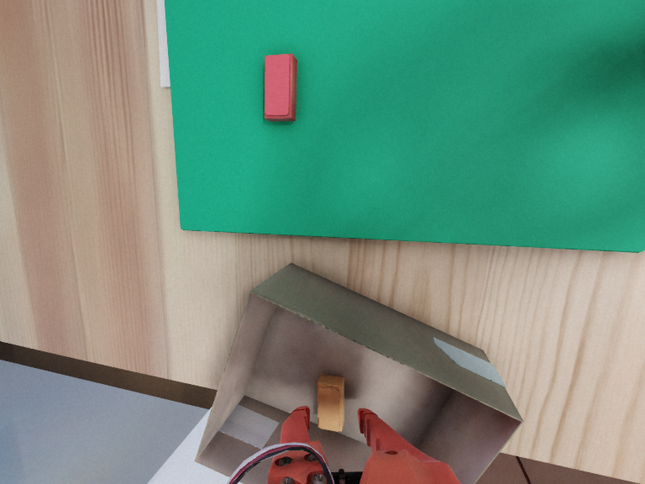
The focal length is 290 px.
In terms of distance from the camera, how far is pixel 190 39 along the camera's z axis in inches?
6.75

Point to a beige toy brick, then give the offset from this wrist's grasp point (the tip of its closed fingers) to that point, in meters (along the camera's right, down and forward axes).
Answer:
[333, 412], offset (0.002, 0.004, 0.008)

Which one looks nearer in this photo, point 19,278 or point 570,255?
point 570,255

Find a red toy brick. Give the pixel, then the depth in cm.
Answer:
(275, 74), 15.3 cm

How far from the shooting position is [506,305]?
6.43 inches

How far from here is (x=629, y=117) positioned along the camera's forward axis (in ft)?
0.423

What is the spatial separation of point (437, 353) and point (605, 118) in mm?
132

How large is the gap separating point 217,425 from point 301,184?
15.3cm

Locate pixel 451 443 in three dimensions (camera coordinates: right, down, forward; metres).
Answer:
(0.068, 0.106, 0.153)

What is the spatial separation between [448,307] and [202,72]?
0.202m

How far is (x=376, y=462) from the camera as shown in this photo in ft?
0.324

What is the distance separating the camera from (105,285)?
0.231 m

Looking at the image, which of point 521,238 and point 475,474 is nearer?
point 475,474

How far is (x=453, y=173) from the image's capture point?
14.9 centimetres

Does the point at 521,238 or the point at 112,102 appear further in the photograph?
the point at 112,102

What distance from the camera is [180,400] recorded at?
1.212 meters

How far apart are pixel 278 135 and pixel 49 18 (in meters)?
0.194

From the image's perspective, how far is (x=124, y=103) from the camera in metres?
0.200

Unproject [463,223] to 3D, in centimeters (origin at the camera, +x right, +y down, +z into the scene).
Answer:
(7.4, -0.9, 15.2)
